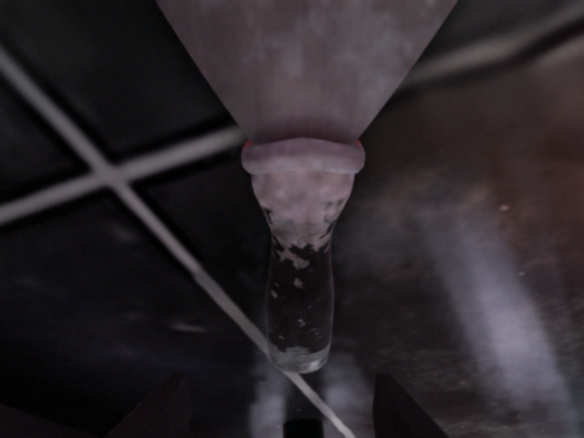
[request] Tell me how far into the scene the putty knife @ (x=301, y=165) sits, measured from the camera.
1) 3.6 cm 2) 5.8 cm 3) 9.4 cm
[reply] 3) 9.4 cm
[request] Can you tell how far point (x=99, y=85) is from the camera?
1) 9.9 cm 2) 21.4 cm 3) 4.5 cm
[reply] 1) 9.9 cm
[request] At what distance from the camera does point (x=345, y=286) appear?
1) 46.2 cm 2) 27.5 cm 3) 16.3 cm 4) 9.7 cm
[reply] 3) 16.3 cm
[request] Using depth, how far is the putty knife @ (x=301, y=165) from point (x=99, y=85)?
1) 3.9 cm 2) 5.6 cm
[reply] 2) 5.6 cm
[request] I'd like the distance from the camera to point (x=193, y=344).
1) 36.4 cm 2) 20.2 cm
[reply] 2) 20.2 cm
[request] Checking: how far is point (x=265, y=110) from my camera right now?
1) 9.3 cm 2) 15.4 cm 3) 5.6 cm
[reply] 1) 9.3 cm
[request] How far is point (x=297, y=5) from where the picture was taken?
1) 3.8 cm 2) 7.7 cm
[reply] 2) 7.7 cm
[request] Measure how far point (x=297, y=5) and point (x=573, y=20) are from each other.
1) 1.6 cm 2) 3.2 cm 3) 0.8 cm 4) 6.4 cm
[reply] 4) 6.4 cm
